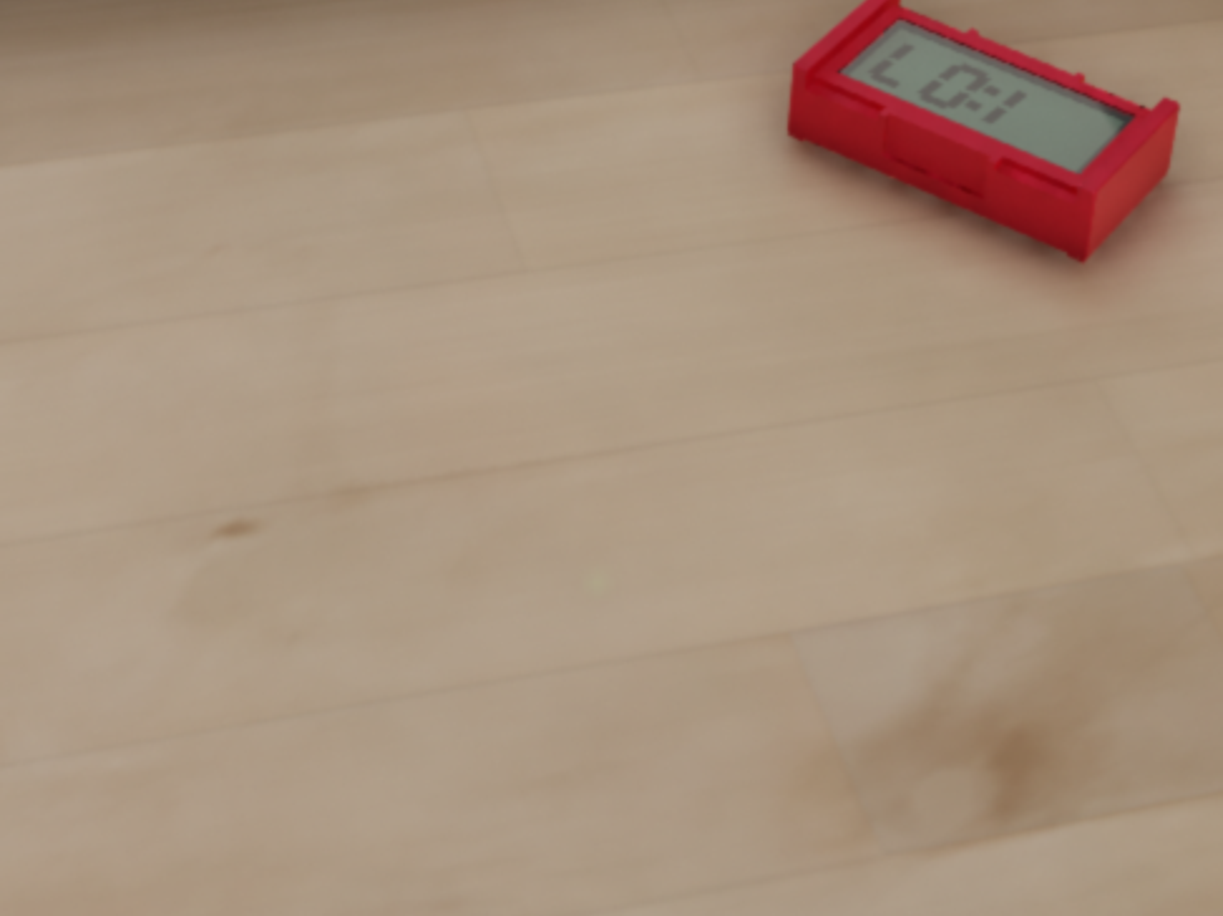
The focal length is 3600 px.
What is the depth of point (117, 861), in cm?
50.8
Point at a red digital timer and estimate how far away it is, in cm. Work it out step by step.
Position in the image: (1075, 169)
Edge pixels: (813, 45), (1149, 191)
Size in pixels = sqrt((1149 - 813)**2 + (191 - 45)**2) = 366 px
Real size ~ 6.6 cm
Depth = focal length * real size / size in pixels = 3600 * 6.6 / 366 = 64.9 cm
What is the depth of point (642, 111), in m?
0.659
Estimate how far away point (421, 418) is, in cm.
58.8
